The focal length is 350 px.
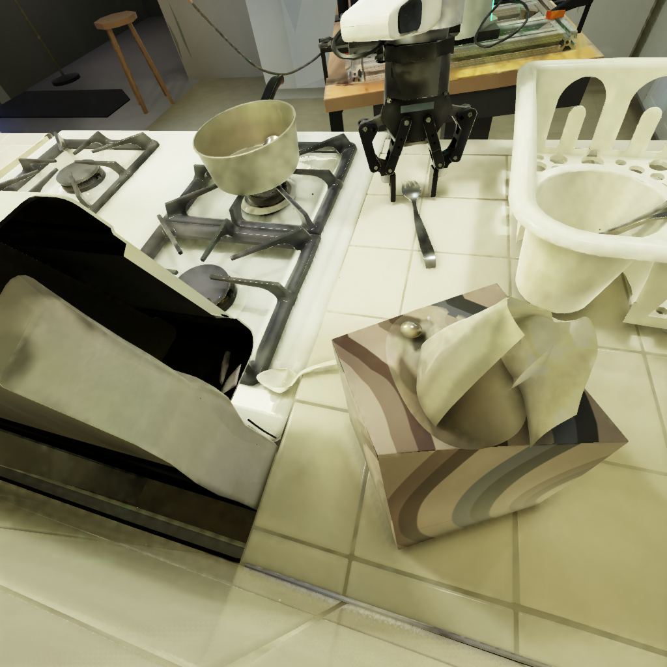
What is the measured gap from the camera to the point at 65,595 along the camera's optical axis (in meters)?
0.07

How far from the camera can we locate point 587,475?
0.26m

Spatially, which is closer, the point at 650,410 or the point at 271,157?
the point at 650,410

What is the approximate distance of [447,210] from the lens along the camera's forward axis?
464 millimetres

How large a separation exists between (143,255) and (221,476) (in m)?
0.14

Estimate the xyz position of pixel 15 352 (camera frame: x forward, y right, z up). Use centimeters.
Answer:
(9.8, -9.0, -0.5)

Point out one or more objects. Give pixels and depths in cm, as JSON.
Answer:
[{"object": "tissue", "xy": [549, 351], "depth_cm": 14.2}, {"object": "silver utensil", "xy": [412, 191], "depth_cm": 47.2}, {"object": "burner grate", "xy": [337, 147], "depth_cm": 57.7}, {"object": "metal pot", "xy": [232, 133], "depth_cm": 55.7}, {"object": "white dish rack", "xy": [604, 194], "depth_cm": 31.3}]

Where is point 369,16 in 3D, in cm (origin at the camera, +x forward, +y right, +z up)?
(30.5, 3.2, 28.0)

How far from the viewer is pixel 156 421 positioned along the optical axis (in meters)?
0.16

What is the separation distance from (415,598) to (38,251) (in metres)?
0.30

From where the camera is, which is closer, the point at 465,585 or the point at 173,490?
the point at 465,585

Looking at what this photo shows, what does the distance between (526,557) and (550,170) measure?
0.32 metres

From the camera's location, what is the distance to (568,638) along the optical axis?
0.21 m

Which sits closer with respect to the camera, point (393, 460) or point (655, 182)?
point (393, 460)

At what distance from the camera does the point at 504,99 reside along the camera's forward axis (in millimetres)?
792

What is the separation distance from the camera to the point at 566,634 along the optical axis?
8.49 inches

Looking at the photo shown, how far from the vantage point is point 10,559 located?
0.09 m

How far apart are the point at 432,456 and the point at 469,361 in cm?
6.1
